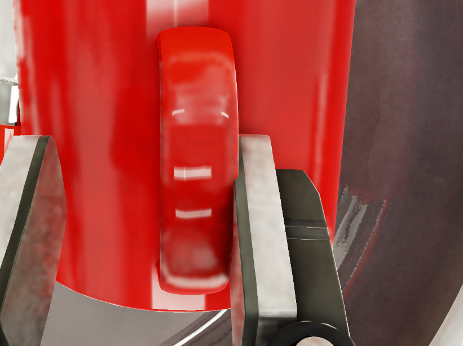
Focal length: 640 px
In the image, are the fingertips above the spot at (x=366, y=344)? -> yes
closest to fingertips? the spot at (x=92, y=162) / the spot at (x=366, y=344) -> the spot at (x=92, y=162)
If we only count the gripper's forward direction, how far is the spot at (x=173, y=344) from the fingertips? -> 0.041 metres
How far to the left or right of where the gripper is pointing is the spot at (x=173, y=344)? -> 0.002 metres right
